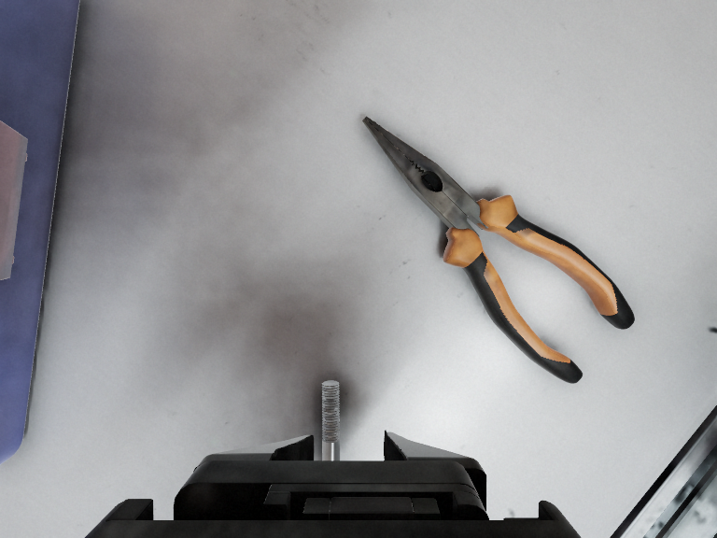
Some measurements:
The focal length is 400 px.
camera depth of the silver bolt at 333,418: 7.7 inches
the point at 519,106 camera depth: 8.0 inches
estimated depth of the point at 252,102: 7.9 inches
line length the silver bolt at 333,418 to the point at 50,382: 5.6 inches
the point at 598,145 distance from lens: 8.0 inches
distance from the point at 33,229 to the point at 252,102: 4.6 inches
